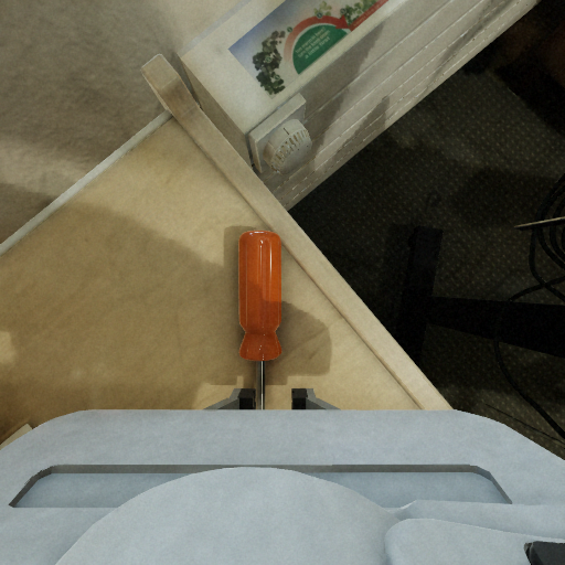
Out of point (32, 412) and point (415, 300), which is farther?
point (415, 300)

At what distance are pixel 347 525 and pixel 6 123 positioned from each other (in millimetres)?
383

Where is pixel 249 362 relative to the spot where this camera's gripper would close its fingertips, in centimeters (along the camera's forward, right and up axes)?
(2.2, -1.9, 1.7)

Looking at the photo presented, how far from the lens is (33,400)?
18.8cm

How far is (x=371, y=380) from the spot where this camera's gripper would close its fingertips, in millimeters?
79

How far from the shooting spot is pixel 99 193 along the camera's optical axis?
0.626 ft

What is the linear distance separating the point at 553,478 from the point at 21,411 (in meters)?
0.30

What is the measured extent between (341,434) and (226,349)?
115 mm

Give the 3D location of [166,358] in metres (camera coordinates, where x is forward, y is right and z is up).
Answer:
(0.189, -0.090, -0.059)

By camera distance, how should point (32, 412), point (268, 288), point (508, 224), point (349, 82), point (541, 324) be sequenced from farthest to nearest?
point (508, 224) > point (541, 324) > point (349, 82) > point (32, 412) > point (268, 288)

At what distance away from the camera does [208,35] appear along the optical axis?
11.09 inches

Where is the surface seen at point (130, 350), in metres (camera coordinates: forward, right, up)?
(0.189, -0.118, -0.053)

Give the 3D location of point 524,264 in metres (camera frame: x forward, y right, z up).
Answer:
(0.894, 0.888, 0.067)

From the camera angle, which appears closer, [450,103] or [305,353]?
[305,353]

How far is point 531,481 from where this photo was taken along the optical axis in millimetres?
71

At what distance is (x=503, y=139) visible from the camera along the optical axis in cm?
90.1

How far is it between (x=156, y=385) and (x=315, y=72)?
362mm

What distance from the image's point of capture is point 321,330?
19.0 cm

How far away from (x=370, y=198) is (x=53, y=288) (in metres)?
0.92

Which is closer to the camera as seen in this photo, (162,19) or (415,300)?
(162,19)

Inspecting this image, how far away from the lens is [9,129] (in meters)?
0.24

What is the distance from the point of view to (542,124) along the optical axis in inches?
35.55

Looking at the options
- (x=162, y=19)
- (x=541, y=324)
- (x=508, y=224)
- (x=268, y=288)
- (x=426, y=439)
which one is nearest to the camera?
(x=426, y=439)

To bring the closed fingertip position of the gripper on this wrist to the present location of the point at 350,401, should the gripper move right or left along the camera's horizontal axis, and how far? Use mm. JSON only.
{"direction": "right", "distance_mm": 59}

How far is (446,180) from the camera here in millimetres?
897

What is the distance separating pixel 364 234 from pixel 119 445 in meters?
0.91

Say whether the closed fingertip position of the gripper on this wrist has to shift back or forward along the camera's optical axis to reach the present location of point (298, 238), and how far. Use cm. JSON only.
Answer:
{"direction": "forward", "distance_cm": 2.0}
